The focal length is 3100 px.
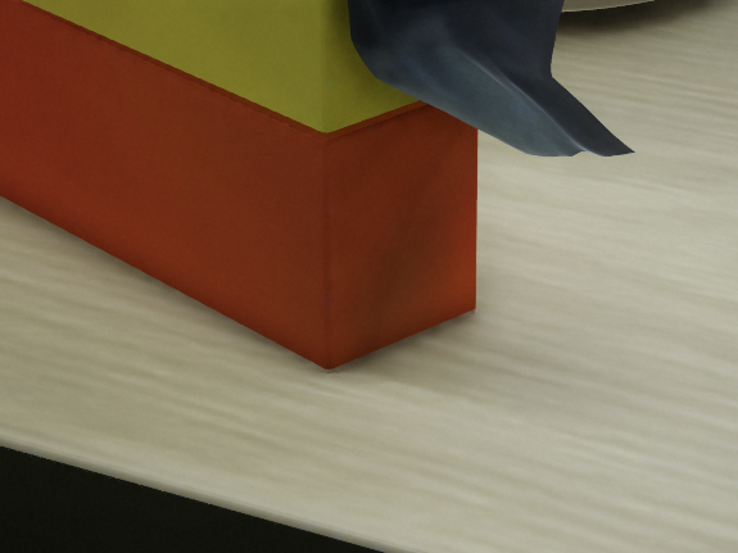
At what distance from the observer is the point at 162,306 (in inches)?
19.09

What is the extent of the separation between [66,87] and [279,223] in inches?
2.08

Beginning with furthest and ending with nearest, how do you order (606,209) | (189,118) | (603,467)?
(606,209) > (189,118) > (603,467)

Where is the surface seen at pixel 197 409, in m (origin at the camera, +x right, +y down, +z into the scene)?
(-0.025, 0.020, 0.455)

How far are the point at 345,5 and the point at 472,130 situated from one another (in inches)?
1.46

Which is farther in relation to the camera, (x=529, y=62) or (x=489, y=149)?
(x=489, y=149)

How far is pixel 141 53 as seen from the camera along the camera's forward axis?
478 mm

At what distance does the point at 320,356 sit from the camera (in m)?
0.465

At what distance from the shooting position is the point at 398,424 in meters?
0.451

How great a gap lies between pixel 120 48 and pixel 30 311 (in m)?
0.043

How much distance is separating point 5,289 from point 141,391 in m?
0.042

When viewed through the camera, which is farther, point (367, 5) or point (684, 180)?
point (684, 180)

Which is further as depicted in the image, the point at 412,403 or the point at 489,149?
the point at 489,149

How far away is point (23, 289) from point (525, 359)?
8.2 cm

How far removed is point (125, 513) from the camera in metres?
0.441

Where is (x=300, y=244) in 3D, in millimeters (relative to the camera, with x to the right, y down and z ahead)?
(-10, -5, 460)

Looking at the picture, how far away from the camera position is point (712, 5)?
0.598 metres

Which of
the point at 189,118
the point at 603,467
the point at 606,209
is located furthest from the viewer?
the point at 606,209

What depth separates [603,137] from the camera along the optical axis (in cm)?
44.5

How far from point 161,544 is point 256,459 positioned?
18 mm

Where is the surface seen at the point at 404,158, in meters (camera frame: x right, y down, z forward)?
(0.005, -0.018, 0.460)

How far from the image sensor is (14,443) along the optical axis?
447 millimetres

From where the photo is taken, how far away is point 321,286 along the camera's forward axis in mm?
459
